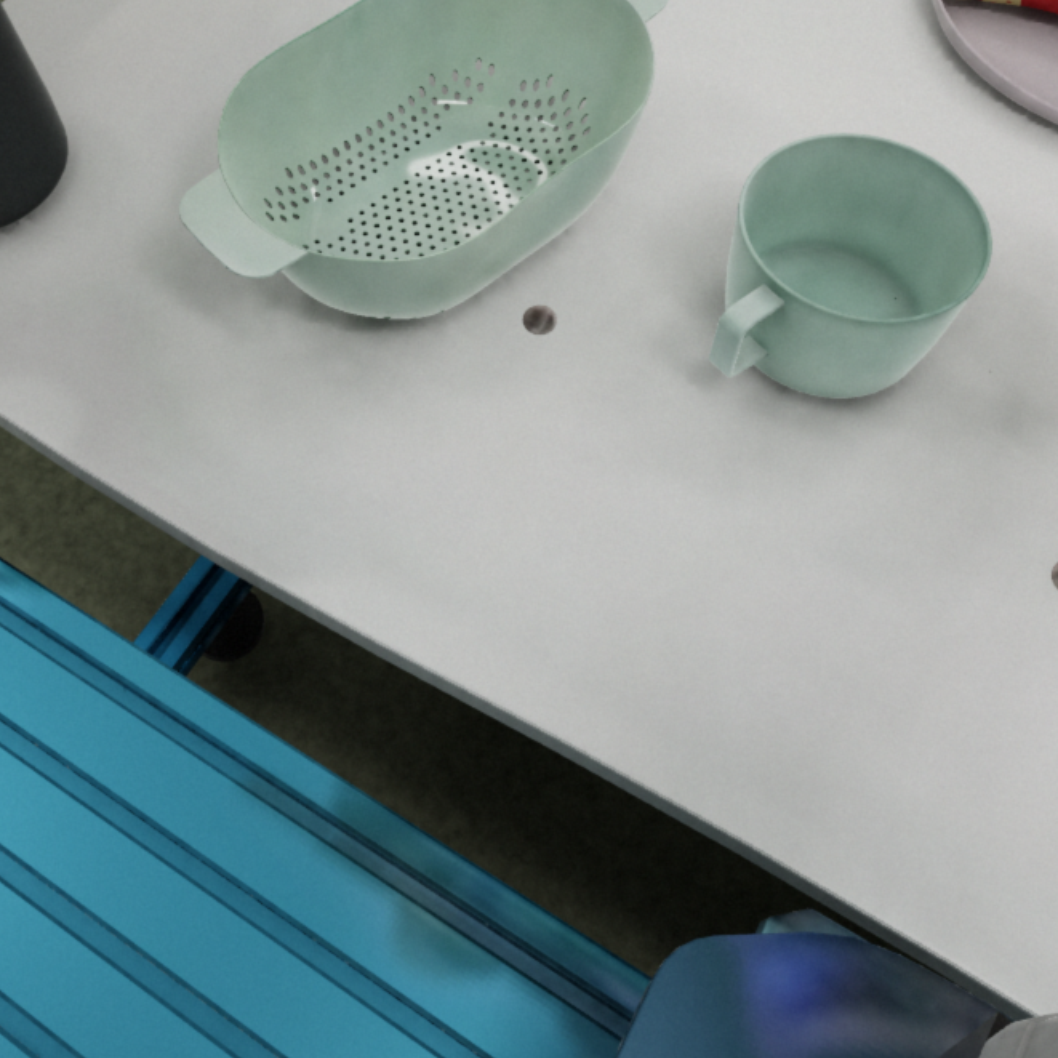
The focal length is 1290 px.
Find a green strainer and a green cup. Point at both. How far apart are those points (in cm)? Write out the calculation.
Green strainer: pixel (498, 23), depth ≈ 79.9 cm
Green cup: pixel (817, 266), depth ≈ 74.9 cm
Difference in the image plane ≈ 23.6 cm
Depth difference = 79.9 − 74.9 = 5.0 cm
Straight-line distance = √(difference in the image plane² + depth difference²) = √(23.6² + 5.0²) = 24.1 cm
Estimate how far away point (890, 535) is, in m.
0.657
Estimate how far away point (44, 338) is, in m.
0.749
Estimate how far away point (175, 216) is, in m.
0.795
